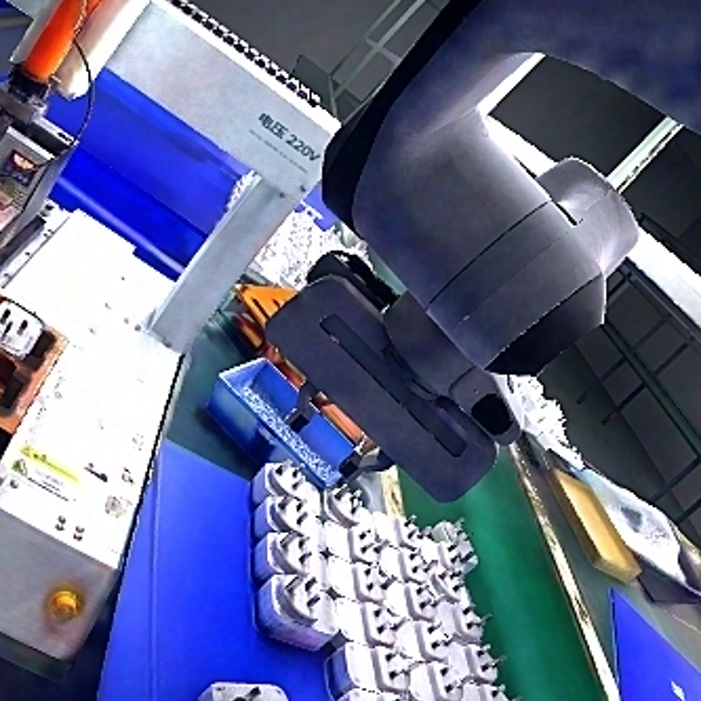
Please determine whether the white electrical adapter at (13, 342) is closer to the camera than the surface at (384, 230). No
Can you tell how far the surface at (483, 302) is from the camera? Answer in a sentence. I'd estimate 340 mm.
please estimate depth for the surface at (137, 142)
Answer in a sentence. I'd estimate 1412 mm.
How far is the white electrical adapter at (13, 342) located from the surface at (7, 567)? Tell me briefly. Approximately 221 mm.
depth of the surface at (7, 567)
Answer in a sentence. It's about 563 mm away.
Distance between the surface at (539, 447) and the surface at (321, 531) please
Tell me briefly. Straight line: 1128 mm.
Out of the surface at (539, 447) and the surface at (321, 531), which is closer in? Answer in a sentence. The surface at (321, 531) is closest.
